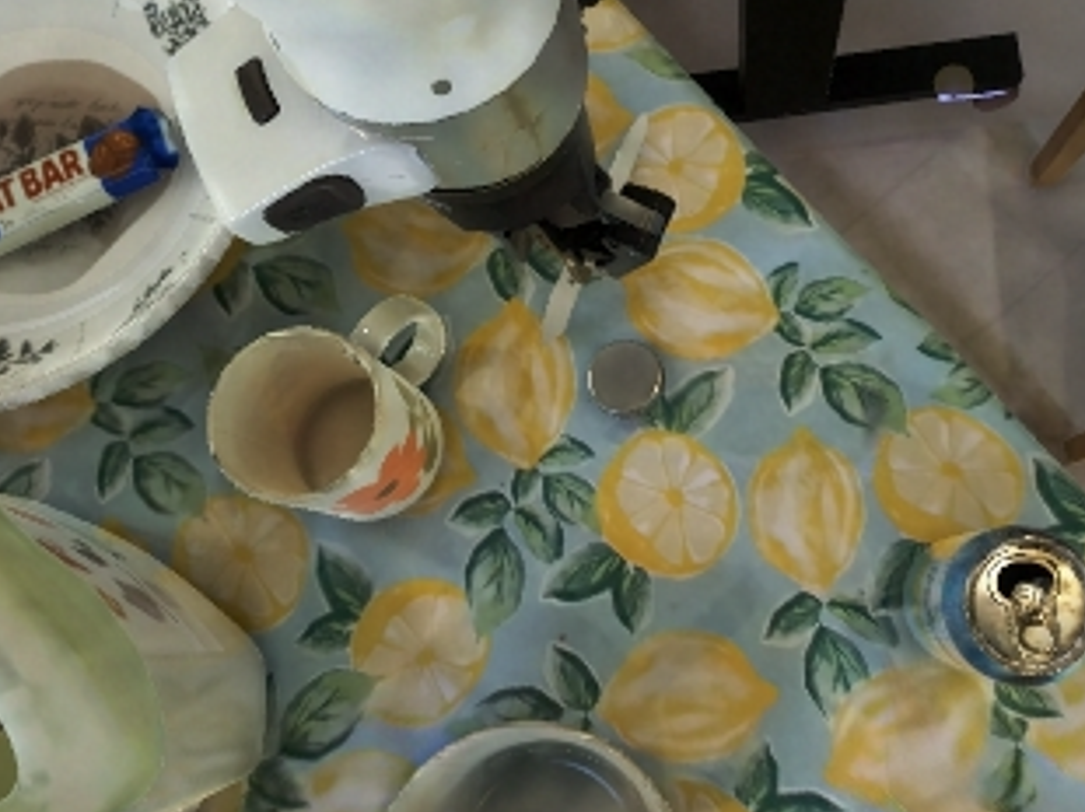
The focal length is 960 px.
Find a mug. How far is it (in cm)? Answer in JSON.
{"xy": [334, 435], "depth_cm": 53.0}
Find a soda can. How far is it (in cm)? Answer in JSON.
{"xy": [1013, 628], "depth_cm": 38.8}
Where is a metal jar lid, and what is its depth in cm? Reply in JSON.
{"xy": [617, 390], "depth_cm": 52.3}
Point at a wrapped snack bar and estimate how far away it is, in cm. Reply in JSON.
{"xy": [117, 159], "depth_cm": 54.6}
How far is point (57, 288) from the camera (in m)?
0.552
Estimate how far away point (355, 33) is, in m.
0.224
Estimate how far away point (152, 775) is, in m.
0.314
